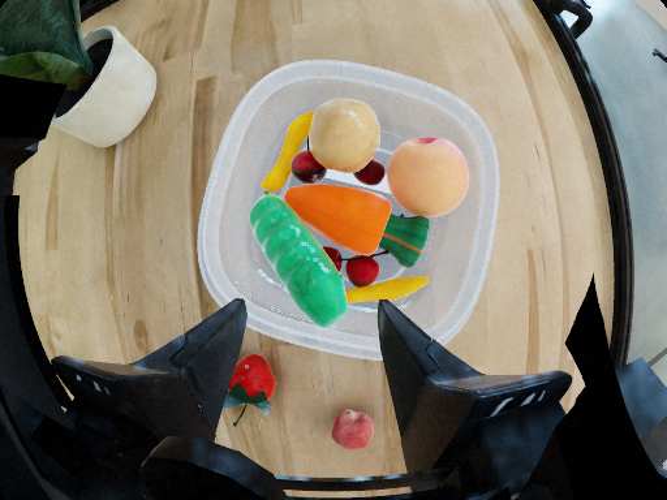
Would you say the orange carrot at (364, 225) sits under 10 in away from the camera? yes
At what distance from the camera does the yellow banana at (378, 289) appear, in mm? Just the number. 181
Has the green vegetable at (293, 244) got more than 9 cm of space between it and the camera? yes
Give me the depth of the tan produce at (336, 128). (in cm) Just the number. 14.9
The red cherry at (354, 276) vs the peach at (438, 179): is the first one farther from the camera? yes
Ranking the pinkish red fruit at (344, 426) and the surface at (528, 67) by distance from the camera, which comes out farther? surface at (528, 67)
